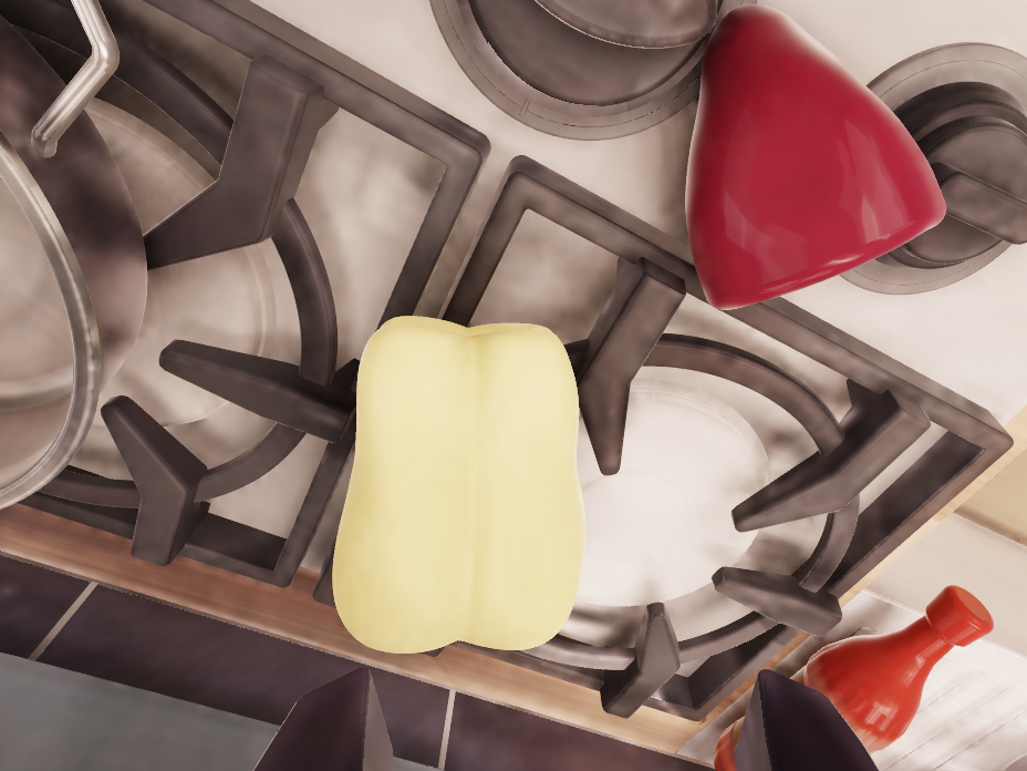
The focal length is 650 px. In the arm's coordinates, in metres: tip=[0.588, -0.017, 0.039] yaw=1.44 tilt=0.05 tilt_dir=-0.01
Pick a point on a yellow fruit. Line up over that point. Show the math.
Yellow fruit: at (489, 424)
Going straight down, the gripper lands at: (565, 608)
Offset right in the image ≈ -0.012 m
Offset up in the image ≈ 0.034 m
Image right, in the arm's axes = (cos(yaw), sin(yaw)) = (cos(1.44), sin(1.44)) = (0.130, 0.991)
Image up, in the arm's axes = (-sin(yaw), cos(yaw)) = (-0.991, 0.130)
Move = offset right * image right + offset up * image up = -0.012 * (0.130, 0.991) + 0.034 * (-0.991, 0.130) = (-0.035, -0.007) m
Target = tip + move = (0.588, -0.017) + (-0.035, -0.007) = (0.553, -0.024) m
Length of the move = sqrt((-0.035)^2 + (-0.007)^2) = 0.036 m
Lined up to begin with (within 0.02 m)? 0.036 >= 0.02, so no
